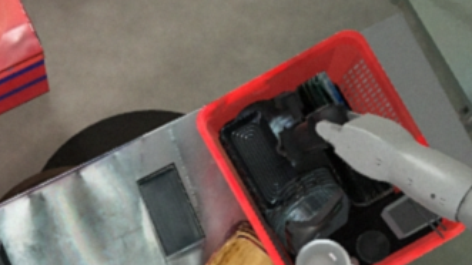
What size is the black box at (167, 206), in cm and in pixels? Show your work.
Actual span ≈ 18.8 cm
Edge pixels: (153, 172), (186, 249)
Span in pixels = √((186 − 153)² + (249 − 172)²) = 84 px
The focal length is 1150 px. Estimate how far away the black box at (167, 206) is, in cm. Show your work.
Depth = focal length × actual span / span in pixels = 1150 × 18.8 / 84 = 257.4 cm
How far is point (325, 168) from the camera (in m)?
2.532
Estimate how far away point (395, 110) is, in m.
2.544
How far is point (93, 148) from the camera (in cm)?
317.3
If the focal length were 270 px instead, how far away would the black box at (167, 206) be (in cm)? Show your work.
Depth = focal length × actual span / span in pixels = 270 × 18.8 / 84 = 60.4 cm
